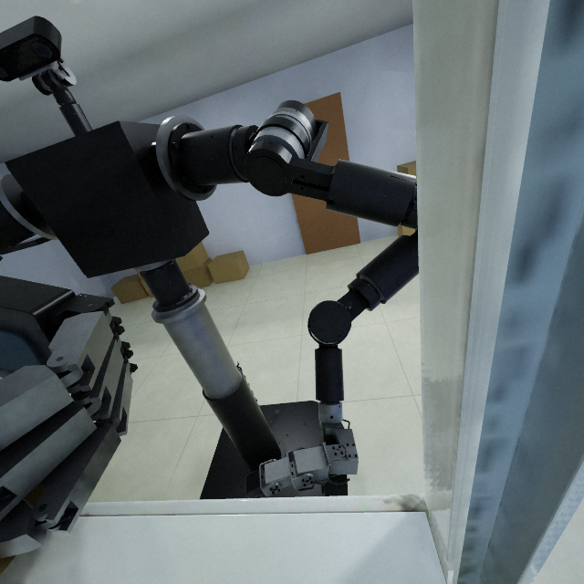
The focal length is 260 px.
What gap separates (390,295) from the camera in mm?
438

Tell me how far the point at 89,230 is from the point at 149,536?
64.2 centimetres

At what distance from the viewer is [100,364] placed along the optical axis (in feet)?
0.635

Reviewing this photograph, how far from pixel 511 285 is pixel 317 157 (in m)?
0.473

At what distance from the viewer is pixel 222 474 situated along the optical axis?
3.963ft

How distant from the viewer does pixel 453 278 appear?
63 mm

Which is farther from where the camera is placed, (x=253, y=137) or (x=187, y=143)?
(x=187, y=143)

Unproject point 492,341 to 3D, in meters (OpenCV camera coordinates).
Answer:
(0.048, 0.012, 0.063)

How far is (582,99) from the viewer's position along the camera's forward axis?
2.39 inches

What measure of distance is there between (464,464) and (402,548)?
102 mm

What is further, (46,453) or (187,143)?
(187,143)

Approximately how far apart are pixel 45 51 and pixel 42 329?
58.5 cm

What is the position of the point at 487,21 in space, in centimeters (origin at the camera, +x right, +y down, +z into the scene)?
(2.8, -3.9, 3.7)

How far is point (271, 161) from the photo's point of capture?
1.400 feet

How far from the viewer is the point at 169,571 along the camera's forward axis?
0.163 m

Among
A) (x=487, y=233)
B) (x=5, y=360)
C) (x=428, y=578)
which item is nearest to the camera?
(x=487, y=233)

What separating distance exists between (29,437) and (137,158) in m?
0.528

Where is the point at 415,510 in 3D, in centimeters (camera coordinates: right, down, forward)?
(7.5, 13.3, 15.8)

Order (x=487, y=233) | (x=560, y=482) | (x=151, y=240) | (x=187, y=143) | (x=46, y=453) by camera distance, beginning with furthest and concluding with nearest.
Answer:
1. (x=151, y=240)
2. (x=187, y=143)
3. (x=46, y=453)
4. (x=560, y=482)
5. (x=487, y=233)

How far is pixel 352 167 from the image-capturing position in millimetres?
405

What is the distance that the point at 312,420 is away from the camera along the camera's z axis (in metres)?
1.328

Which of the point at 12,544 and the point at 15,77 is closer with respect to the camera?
the point at 12,544

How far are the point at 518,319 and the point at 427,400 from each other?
4.6 centimetres
